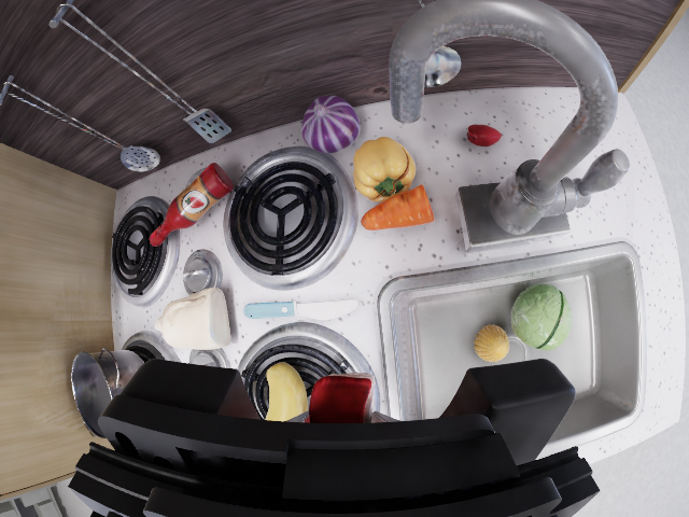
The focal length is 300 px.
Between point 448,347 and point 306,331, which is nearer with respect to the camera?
point 306,331

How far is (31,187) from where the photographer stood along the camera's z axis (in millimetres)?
209

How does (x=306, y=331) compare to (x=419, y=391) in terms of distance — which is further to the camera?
(x=419, y=391)

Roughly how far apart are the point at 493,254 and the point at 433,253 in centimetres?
5.2

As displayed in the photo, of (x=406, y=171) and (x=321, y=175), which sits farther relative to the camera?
(x=321, y=175)

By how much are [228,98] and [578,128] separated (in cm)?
26.5

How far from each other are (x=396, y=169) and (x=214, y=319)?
19.9 centimetres

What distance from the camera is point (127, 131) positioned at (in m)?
0.239

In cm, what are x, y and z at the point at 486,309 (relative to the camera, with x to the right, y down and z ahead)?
(14.6, 5.3, 28.5)

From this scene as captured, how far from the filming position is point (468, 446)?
3.2 cm

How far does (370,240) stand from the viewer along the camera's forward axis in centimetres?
25.4

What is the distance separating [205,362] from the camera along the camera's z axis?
10.40 inches

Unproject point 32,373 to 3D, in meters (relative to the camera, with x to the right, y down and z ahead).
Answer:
(-0.339, 0.125, 0.185)

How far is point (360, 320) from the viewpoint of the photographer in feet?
0.811

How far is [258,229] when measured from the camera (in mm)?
260

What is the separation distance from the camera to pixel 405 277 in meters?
0.241

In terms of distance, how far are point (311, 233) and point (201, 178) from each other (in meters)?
0.123
